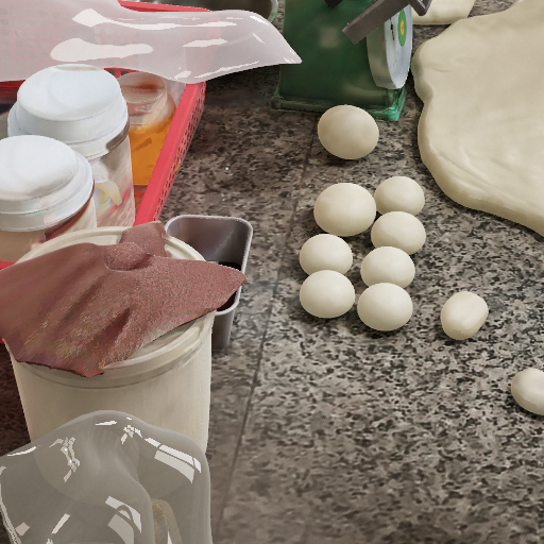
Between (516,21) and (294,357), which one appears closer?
(294,357)

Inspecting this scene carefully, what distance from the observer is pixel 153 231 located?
1.540 meters

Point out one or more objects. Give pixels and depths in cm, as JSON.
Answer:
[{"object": "reddish-brown cloth", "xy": [71, 287], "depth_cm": 143.9}, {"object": "dough ball", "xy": [349, 136], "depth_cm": 187.7}]

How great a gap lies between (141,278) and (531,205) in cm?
52.5

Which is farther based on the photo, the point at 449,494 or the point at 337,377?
the point at 337,377

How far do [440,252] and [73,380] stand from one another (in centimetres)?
50.4

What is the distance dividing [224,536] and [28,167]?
390 mm

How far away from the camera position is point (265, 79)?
203.9 centimetres

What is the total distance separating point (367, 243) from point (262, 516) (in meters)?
0.384

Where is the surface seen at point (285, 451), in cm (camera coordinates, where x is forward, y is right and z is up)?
(158.3, 1.2, -16.0)

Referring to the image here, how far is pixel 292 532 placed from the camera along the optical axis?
1.509m

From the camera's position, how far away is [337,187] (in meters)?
1.812

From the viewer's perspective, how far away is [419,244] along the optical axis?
1776 millimetres

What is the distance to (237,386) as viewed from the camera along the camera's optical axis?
164.9cm

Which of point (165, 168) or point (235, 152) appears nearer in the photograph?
point (165, 168)

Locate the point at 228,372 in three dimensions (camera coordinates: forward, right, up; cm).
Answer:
(166.3, -4.0, -9.4)

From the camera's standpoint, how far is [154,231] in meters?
1.541

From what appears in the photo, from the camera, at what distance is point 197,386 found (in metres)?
1.495
